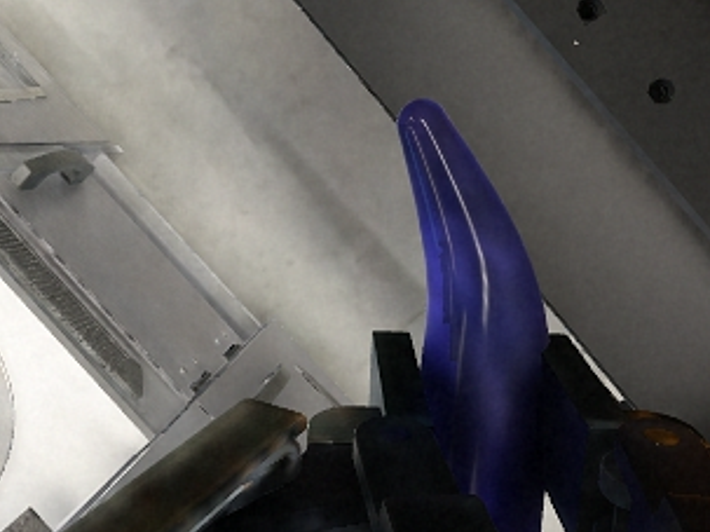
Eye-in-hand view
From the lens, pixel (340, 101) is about 37 inches away.
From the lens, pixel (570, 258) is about 9 inches away.
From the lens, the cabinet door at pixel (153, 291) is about 29 inches away.
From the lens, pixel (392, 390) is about 6 inches away.
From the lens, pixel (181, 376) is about 26 inches away.
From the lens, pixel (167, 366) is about 25 inches away.
